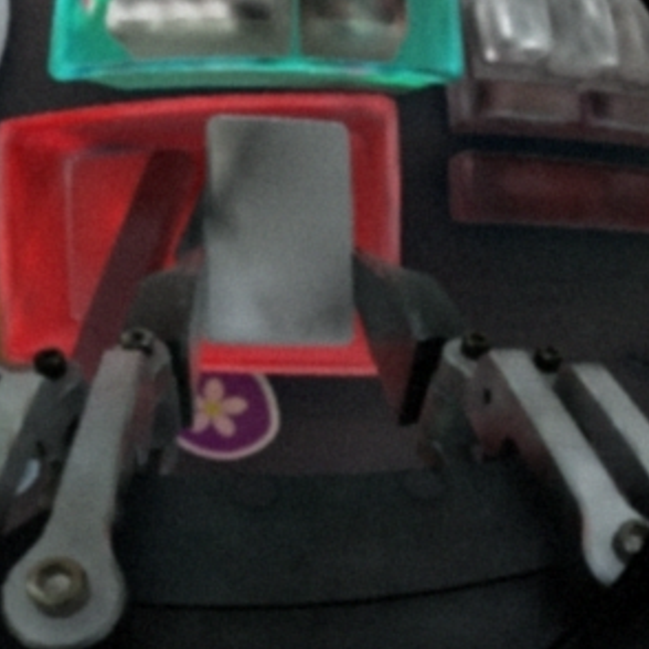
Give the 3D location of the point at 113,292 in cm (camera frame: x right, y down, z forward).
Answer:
(-7.1, -1.1, 15.6)

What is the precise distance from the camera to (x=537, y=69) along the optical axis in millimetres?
168

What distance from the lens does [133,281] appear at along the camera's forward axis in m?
0.158

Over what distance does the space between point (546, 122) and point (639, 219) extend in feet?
0.215

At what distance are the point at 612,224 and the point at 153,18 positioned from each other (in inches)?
8.07

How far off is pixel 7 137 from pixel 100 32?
62 mm

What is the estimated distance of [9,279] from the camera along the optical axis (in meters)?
0.158

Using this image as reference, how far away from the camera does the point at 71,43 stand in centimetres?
14.8

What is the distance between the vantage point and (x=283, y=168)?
13.1 centimetres

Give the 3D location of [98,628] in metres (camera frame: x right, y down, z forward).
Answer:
(-0.015, 0.023, 0.029)

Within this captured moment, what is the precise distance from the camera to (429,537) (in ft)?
0.155

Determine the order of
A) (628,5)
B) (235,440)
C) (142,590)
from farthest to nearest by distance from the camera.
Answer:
(235,440) → (628,5) → (142,590)

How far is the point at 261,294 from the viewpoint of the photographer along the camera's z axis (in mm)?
128

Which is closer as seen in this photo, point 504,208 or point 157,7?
point 157,7

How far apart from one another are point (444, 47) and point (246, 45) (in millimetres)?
73

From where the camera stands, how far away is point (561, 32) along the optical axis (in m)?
0.143

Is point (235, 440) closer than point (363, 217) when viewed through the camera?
No

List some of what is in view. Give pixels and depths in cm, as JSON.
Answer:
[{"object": "grey rectangular block", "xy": [303, 204], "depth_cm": 13.2}, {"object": "reddish-brown tray", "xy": [517, 115], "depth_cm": 16.9}]
